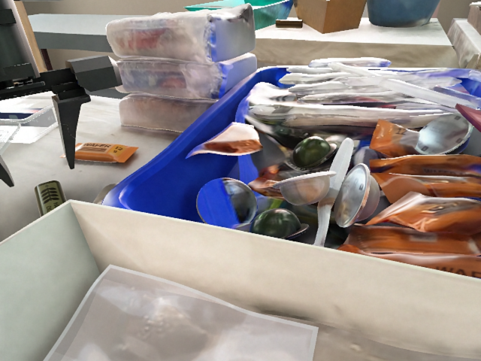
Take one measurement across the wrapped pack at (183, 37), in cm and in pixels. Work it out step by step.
Real size ~ 20.9 cm
Endpoints: (110, 45), (255, 31)
Size in the image = sqrt((255 - 110)**2 + (45 - 31)**2) = 146 px
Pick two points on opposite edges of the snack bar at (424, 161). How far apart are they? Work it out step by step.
Real size ~ 1.9 cm
Endpoints: (424, 175), (425, 154)
Size in the image = sqrt((425 - 424)**2 + (175 - 154)**2) = 21 px
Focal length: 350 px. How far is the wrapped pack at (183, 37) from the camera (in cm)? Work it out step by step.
Depth = focal length * real size / size in the image = 350 * 20.9 / 146 = 50.1 cm
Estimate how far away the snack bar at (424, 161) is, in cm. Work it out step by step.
Depth = focal length * real size / size in the image = 350 * 1.9 / 21 = 31.7 cm
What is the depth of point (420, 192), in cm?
30.1
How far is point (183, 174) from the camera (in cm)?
33.1
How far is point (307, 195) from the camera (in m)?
0.282
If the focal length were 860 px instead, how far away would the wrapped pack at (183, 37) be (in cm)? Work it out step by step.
Depth = focal length * real size / size in the image = 860 * 20.9 / 146 = 123.1 cm
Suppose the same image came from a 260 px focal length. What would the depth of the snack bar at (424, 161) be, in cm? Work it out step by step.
Depth = focal length * real size / size in the image = 260 * 1.9 / 21 = 23.5 cm
